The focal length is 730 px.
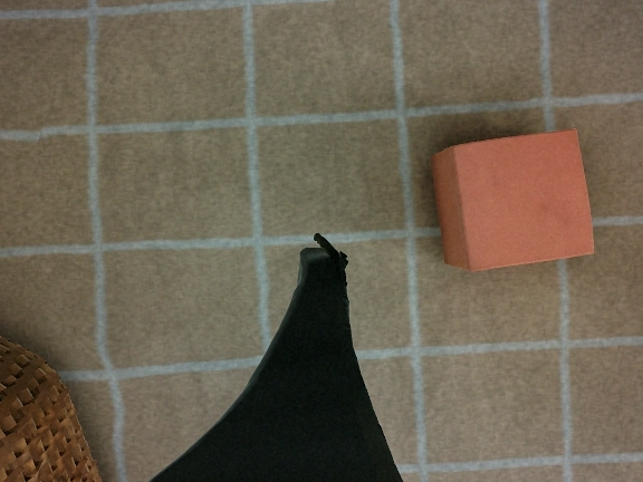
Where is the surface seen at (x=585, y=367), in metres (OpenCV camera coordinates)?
(0.085, 0.041, 0.238)

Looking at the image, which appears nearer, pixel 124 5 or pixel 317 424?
pixel 317 424

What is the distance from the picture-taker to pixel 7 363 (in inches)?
8.28

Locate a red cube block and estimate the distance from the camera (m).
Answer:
[501,189], 0.202 m

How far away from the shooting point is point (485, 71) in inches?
9.26

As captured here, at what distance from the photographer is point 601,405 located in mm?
239

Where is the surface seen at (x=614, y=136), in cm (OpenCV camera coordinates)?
(9.4, -3.4, 23.7)

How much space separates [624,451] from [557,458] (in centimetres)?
2.2

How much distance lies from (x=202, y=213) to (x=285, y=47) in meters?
0.060

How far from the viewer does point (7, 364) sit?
0.687 ft

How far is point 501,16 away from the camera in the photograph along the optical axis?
234 mm

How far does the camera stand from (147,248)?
23.6 cm

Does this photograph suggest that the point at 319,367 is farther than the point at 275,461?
Yes

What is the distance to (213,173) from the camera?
0.234 metres

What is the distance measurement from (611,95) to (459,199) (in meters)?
0.073

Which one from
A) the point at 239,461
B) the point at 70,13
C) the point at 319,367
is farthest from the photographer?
the point at 70,13

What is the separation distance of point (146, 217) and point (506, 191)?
113 millimetres

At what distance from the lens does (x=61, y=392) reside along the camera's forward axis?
0.224 metres
